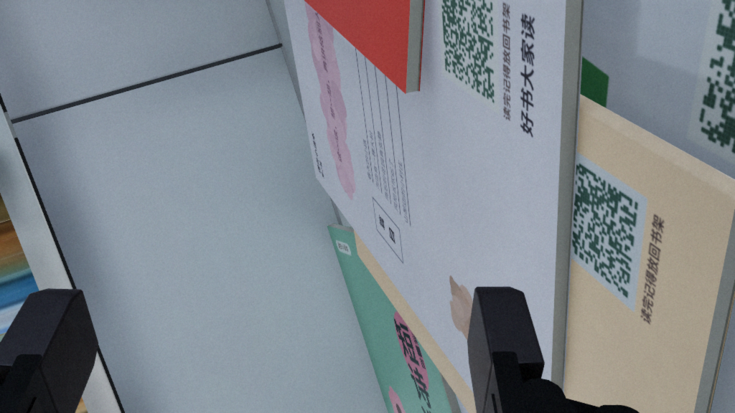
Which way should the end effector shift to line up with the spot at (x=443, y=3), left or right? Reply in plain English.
In the photo, the spot at (x=443, y=3) is found to the right of the gripper.
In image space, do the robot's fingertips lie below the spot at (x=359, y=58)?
Yes.
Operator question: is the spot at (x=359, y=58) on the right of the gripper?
yes
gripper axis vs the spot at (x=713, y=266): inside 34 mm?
no
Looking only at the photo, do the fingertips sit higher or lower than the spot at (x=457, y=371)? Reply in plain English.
The fingertips are higher in the photo.
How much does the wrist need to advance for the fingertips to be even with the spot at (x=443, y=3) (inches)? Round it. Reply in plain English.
The gripper's remaining advance to be level with the spot at (x=443, y=3) is 4 in.
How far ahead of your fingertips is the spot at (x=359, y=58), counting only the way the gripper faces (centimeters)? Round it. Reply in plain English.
The forward distance from the fingertips along the gripper's axis to the spot at (x=359, y=58) is 16 cm.
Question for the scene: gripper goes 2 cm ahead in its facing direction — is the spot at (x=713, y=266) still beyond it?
no
